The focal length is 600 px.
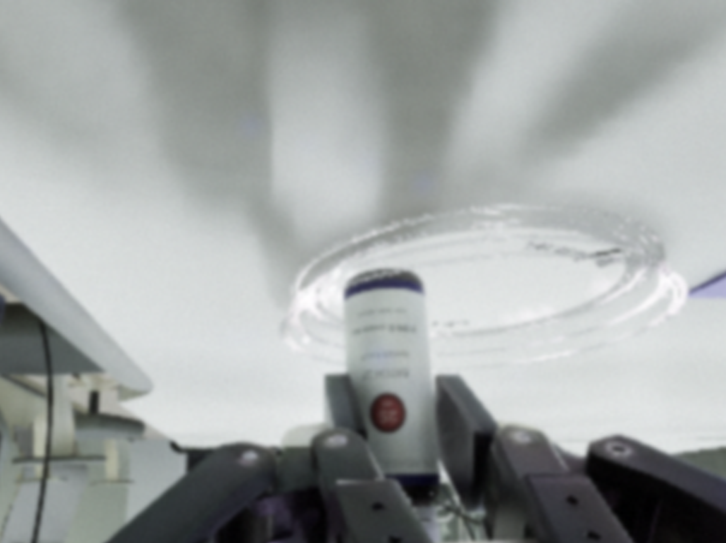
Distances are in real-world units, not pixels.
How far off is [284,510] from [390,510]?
0.097 ft

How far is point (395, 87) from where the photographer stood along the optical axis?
106 millimetres

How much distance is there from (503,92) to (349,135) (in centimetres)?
2.8

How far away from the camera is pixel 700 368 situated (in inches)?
13.56

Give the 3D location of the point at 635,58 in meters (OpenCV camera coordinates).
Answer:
(0.043, -0.033, 0.105)

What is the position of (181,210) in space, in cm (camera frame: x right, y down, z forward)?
(-4.4, -1.4, 14.1)

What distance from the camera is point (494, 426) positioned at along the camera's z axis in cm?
13.6

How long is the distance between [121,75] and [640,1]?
79 mm

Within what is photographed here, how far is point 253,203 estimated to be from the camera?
0.458ft

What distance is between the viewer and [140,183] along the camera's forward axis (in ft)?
0.422

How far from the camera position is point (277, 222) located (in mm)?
149

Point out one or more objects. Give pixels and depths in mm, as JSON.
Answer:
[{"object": "clear round container", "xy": [506, 308], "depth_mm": 215}]

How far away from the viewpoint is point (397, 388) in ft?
0.507

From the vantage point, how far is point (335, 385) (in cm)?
15.5
